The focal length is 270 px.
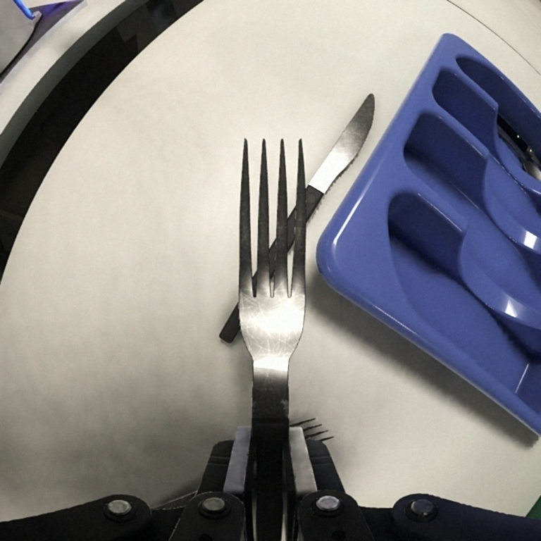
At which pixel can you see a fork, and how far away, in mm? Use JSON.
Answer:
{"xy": [278, 333], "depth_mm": 81}

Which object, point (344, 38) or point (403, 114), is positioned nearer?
point (403, 114)

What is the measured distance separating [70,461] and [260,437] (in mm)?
228

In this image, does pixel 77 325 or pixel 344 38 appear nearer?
pixel 77 325

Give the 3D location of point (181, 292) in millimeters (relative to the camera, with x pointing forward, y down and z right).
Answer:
(166, 14, -57)

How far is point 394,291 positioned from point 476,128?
0.624 ft

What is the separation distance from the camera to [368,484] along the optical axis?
0.157m

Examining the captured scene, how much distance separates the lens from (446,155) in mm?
155

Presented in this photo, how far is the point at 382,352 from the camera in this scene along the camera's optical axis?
166mm

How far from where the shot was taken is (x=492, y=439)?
0.527 feet

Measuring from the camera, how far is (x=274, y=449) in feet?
0.230

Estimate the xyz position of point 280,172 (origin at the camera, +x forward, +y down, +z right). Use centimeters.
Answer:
(7.5, -2.8, 0.3)

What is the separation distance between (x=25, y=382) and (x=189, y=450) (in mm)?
163

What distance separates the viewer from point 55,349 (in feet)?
0.524

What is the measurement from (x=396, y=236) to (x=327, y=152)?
0.076 m

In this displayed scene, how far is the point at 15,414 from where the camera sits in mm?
151

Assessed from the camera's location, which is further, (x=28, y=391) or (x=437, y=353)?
(x=28, y=391)

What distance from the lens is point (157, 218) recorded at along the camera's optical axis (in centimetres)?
17.0

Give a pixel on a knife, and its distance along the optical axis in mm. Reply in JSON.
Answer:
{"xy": [332, 168], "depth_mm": 170}
